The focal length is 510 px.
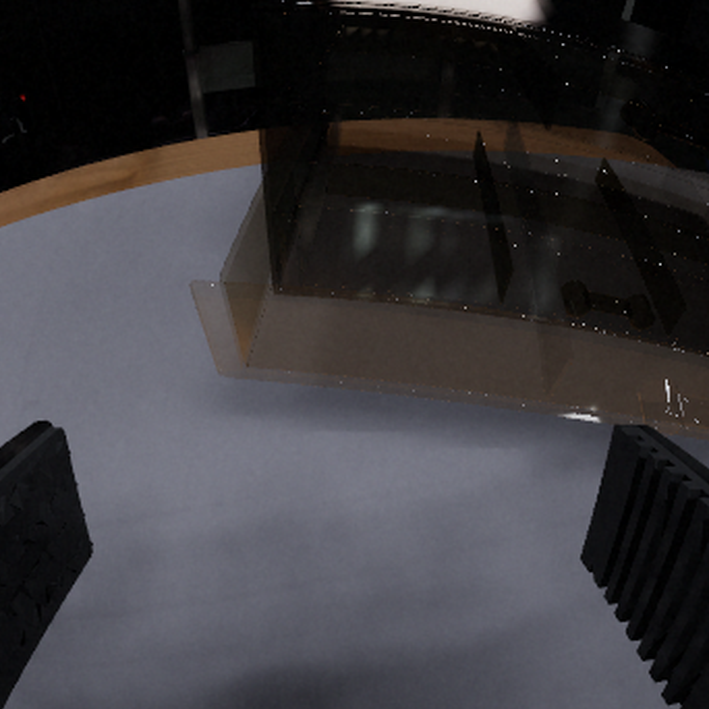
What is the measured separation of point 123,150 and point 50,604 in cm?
192.3

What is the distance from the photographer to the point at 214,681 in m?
0.10

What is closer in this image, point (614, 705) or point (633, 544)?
point (633, 544)

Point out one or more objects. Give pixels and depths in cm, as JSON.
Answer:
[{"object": "transparent divided box", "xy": [703, 256], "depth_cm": 14.3}]

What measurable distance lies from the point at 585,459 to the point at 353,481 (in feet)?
0.24

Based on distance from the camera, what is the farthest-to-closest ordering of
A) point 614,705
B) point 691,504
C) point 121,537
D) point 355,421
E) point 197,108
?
1. point 197,108
2. point 355,421
3. point 121,537
4. point 614,705
5. point 691,504

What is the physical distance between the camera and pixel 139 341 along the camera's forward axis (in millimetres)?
170

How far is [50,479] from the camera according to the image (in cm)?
6.1

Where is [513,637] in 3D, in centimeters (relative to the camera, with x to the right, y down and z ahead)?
(4.0, 6.8, 10.8)

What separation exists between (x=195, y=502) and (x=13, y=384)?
0.296 feet

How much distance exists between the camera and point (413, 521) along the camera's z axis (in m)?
0.13

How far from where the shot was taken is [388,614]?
0.11 metres

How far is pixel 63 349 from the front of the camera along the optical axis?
16.8 cm

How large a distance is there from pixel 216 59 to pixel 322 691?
1590 mm

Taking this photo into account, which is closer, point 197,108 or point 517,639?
point 517,639

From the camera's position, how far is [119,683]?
96mm

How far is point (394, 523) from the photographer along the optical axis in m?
0.13

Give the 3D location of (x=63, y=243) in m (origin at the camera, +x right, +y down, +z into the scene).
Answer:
(-0.136, -0.058, 0.214)
